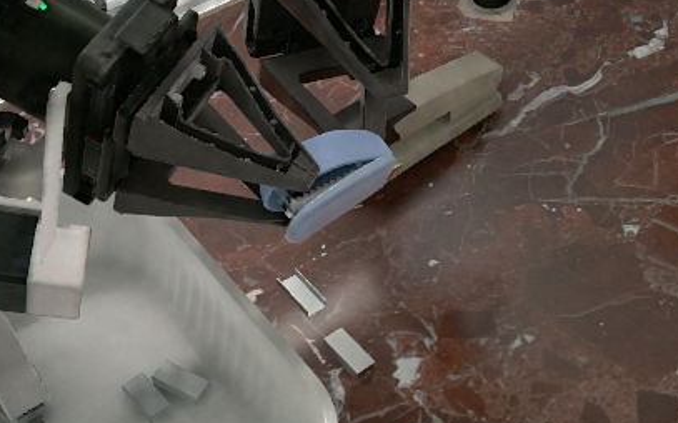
**Question:** How far into the scene is the blue small stapler located at [353, 159], counting from the camera? Tell me briefly.
**Answer:** 455 millimeters.

**Question:** How far into the scene is the spot at pixel [592, 19], counting from the camera? Tell me briefly.
**Answer:** 763 millimeters.

**Question:** How far into the scene is the spot at pixel [522, 300], counting from the camera? Tell me briefly.
**Answer:** 578 millimeters.

